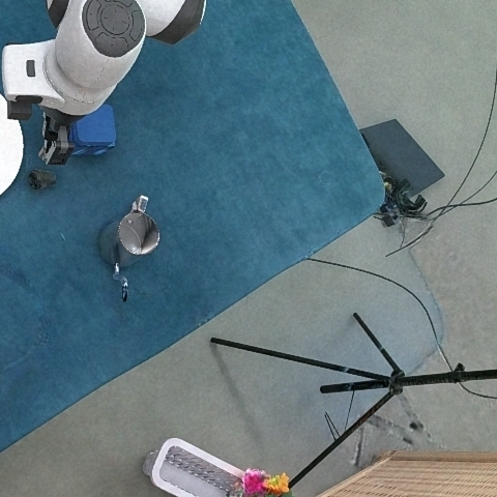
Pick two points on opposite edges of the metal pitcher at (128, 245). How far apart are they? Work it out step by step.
Actual size ≈ 7.4 cm
Endpoints: (102, 230), (144, 254)
Size in the image = √((144 - 102)² + (254 - 230)²) = 48 px
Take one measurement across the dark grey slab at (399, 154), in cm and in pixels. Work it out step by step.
Actual size ≈ 25.0 cm
Endpoints: (380, 123), (422, 190)
Size in the image = √((422 - 380)² + (190 - 123)²) = 79 px
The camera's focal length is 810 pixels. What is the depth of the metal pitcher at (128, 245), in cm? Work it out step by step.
Depth = focal length · actual size / size in the image = 810 · 7.4 / 48 = 124.9 cm
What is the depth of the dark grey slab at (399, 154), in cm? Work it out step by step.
Depth = focal length · actual size / size in the image = 810 · 25.0 / 79 = 256.3 cm
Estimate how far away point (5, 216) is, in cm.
116.9
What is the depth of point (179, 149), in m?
1.334
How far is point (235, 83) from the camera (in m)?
1.416
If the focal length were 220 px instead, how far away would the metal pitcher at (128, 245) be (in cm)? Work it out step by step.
Depth = focal length · actual size / size in the image = 220 · 7.4 / 48 = 33.9 cm
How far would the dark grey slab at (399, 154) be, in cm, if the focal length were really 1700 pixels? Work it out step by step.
Depth = focal length · actual size / size in the image = 1700 · 25.0 / 79 = 538.0 cm
